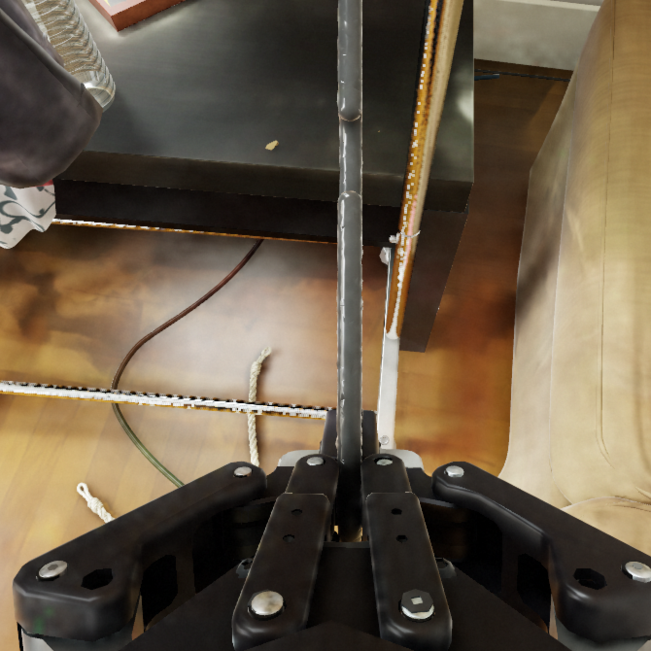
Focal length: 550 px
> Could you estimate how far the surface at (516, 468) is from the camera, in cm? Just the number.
71.8
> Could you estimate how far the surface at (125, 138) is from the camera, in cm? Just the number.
54.5
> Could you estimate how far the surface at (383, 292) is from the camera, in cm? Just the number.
96.9
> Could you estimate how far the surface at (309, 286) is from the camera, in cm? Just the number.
98.1
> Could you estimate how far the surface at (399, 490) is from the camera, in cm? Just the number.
13.6
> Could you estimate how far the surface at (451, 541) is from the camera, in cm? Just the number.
14.2
